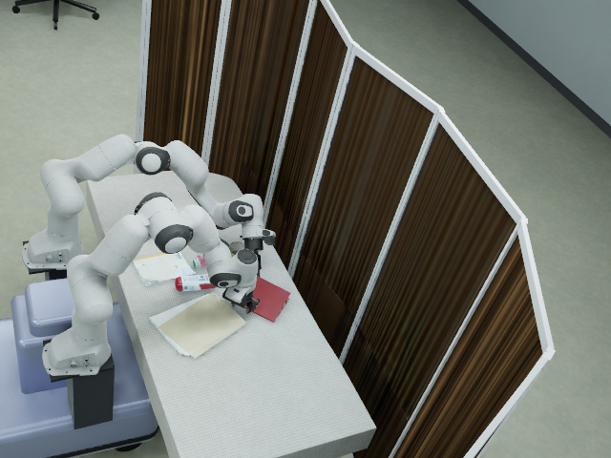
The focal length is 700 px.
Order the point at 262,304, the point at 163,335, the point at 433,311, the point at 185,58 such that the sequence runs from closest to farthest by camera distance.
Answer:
1. the point at 433,311
2. the point at 163,335
3. the point at 262,304
4. the point at 185,58

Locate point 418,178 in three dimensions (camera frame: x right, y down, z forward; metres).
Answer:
(0.386, -0.171, 2.385)

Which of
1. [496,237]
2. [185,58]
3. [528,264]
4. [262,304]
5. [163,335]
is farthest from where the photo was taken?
[185,58]

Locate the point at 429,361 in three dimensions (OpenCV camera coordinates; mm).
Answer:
(428, 457, 2416)

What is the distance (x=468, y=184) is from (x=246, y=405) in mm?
1057

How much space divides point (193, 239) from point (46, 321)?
0.677 m

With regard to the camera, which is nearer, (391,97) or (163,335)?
(391,97)

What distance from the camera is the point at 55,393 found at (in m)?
2.685

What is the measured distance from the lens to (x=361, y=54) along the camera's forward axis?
7.958 ft

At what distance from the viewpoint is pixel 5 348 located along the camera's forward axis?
2783mm

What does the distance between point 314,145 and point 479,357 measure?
120.4 cm

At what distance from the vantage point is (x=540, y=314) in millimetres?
1632

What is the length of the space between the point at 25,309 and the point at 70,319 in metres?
0.204

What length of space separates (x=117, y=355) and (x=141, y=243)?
0.936 m

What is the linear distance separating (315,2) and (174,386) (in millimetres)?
1566

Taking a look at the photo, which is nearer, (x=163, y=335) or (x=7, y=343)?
(x=163, y=335)

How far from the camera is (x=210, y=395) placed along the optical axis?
7.891 ft

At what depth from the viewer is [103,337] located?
7.667ft

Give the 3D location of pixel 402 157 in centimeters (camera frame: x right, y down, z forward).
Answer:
(33.9, -24.9, 244.2)

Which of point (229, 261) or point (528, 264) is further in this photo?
point (229, 261)

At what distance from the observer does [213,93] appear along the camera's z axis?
3.414m

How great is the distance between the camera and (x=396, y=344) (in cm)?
262.2

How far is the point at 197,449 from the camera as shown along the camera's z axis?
2.247 meters
